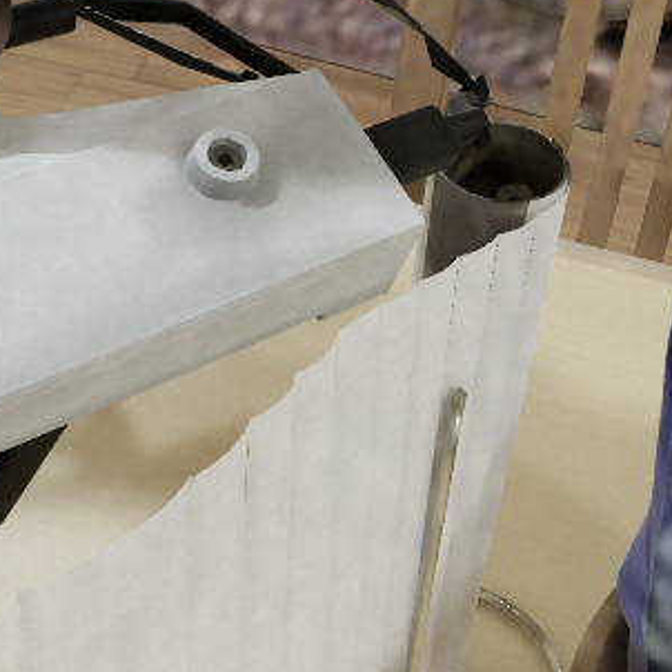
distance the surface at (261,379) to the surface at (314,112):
23.5 inches
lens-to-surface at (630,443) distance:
34.6 inches
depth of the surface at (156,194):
11.1 inches
